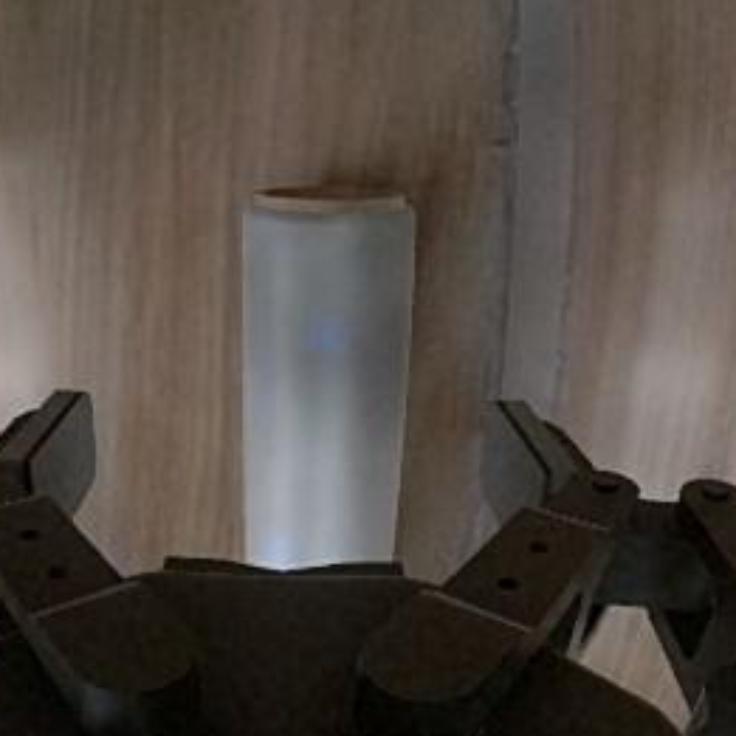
The spot at (664,102) is further than the spot at (80,444) by how much (cm)? Answer: Something like 4.9 centimetres.
Please tell me the depth of the plastic wrap roll seen at (331,320) as seen from the camera. Report lengths in cm. Answer: About 17.1 centimetres.
Is the distance from the camera to the spot at (390,726) smaller than the distance from the camera to the spot at (697,117)? True or false? Answer: true
Please tell me the depth of the spot at (201,497) as seen from the camera. Report lengths in cm. Answer: Around 25.0 centimetres.
Find the depth of the spot at (4,94). Report lengths in cm. Answer: About 21.2 centimetres.
